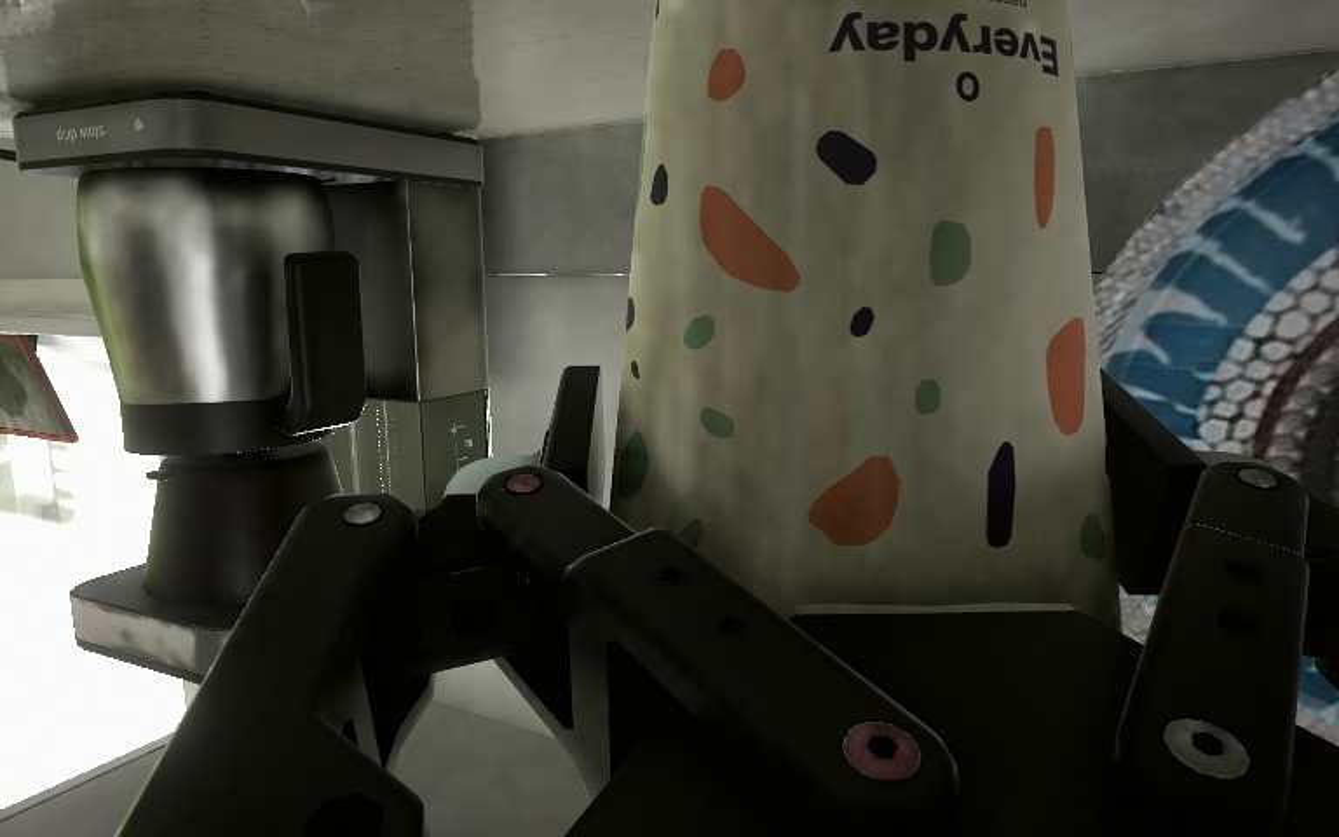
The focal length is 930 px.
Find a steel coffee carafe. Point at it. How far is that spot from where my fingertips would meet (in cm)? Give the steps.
Where the fingertips would meet: at (816, 390), depth: about 16.8 cm
Steel coffee carafe: at (197, 321), depth: about 55.2 cm
Forward = object depth - fingertip depth = 55.2 - 16.8 = 38.4 cm
Right of the fingertips: about -30.8 cm
Down from the fingertips: about -5.3 cm
Straight-line distance = sqrt(forward^2 + right^2 + down^2) = sqrt(38.4^2 + (-30.8)^2 + (-5.3)^2) = 49.5 cm
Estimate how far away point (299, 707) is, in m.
0.080
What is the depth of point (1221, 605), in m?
0.086
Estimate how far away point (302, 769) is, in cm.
7.4
